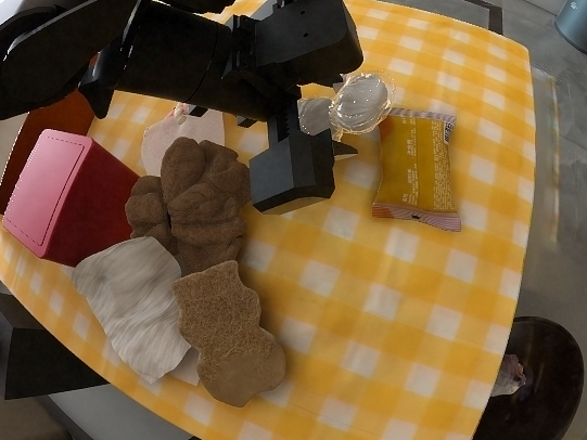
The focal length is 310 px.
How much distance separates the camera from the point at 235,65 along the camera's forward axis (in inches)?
6.30

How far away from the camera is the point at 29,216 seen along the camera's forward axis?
0.730 ft

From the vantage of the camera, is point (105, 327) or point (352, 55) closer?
point (352, 55)

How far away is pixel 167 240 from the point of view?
258mm

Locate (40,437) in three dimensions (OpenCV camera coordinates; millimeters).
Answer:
(-750, 583, 513)

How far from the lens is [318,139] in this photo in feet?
0.632

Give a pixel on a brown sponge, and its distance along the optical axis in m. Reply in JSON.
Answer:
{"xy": [227, 320], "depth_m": 0.236}

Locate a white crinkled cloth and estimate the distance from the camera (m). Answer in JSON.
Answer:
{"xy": [125, 271], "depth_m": 0.244}

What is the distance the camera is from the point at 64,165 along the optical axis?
230 mm

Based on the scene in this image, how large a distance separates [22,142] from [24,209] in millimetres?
128

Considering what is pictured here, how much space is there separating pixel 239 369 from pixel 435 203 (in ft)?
0.722

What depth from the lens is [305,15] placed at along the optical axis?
0.155 m

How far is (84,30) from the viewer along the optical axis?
94 mm

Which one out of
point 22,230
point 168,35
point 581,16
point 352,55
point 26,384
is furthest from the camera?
point 581,16

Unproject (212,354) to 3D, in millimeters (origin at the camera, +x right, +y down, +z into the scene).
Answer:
(-66, 105, 223)

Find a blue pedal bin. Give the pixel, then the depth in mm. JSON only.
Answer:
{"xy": [585, 22], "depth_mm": 645}

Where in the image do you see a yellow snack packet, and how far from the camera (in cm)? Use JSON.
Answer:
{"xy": [421, 176], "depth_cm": 25.8}

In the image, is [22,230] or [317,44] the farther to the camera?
[22,230]

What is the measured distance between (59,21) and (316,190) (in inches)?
6.47

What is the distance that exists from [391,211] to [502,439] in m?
0.538

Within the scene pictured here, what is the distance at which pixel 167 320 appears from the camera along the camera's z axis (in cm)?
25.0
